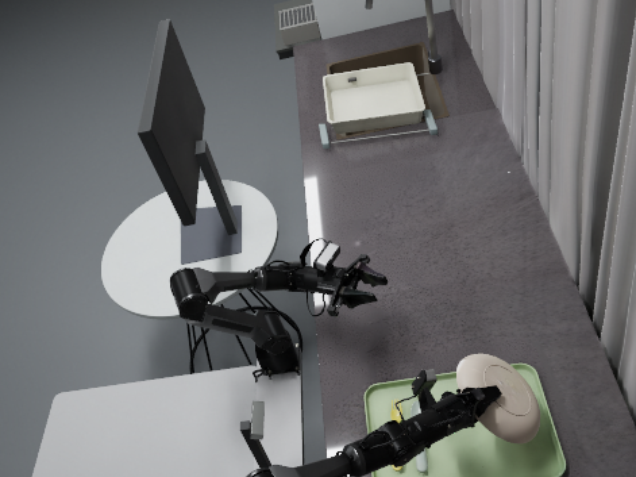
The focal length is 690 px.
> How far away does the white rectangular container seen at (355,104) sit from the point where this was shot? Spell it out.
two hundred thirty centimetres
> Is the cream plate seen at (511,414) or pixel (351,119) the nearer one?
the cream plate seen at (511,414)
> For pixel (278,247) and pixel (318,449), whose distance to the camera is larger?
pixel (278,247)
> What depth does the camera see pixel (172,219) at? Spell it out.
two hundred thirty-two centimetres
